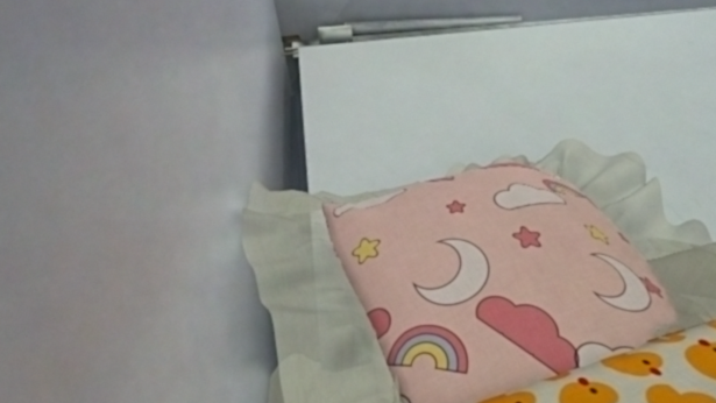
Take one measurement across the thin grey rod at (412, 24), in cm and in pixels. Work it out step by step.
Actual size ≈ 14.6 cm
Edge pixels: (319, 35), (481, 17)
Size in pixels = sqrt((481 - 319)^2 + (35 - 17)^2) = 163 px
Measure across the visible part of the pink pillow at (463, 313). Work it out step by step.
Actual size ≈ 14.1 cm
Edge pixels: (278, 360), (649, 267)
Size in pixels = sqrt((649 - 278)^2 + (360 - 267)^2) = 382 px
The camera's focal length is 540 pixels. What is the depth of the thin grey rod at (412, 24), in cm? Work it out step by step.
Distance = focal length * actual size / size in pixels = 540 * 14.6 / 163 = 48.4 cm
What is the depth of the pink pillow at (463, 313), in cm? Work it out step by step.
Distance = focal length * actual size / size in pixels = 540 * 14.1 / 382 = 19.9 cm
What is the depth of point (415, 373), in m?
0.172
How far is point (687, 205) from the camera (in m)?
0.294
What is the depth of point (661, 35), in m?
0.445
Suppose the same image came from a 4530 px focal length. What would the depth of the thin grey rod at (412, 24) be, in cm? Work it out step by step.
Distance = focal length * actual size / size in pixels = 4530 * 14.6 / 163 = 405.8 cm
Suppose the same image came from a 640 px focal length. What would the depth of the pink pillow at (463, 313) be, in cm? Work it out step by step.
Distance = focal length * actual size / size in pixels = 640 * 14.1 / 382 = 23.6 cm
